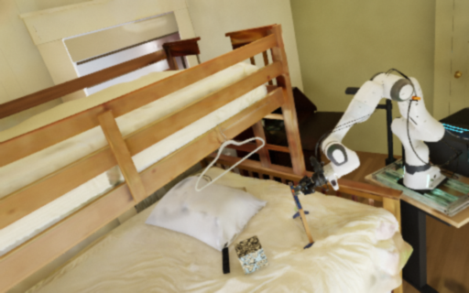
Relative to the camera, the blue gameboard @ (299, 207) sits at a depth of 1.57 m.
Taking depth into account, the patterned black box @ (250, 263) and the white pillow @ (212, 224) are 0.34 m apart.
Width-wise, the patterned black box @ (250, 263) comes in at 0.12 m.
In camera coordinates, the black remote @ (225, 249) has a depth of 1.74 m.
